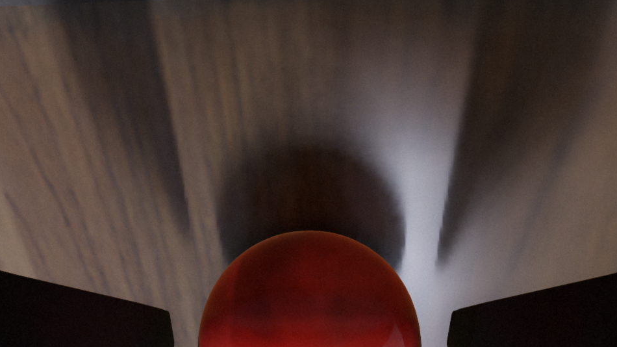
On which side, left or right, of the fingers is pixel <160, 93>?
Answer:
left
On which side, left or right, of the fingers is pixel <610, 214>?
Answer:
right
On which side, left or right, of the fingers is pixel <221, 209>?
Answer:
left
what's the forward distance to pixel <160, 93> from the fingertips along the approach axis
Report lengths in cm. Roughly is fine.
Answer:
3 centimeters
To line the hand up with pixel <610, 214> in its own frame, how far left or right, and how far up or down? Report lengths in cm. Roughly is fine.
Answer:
right: 8 centimeters; up: 3 centimeters
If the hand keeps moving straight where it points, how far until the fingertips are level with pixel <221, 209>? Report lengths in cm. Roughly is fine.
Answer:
3 centimeters
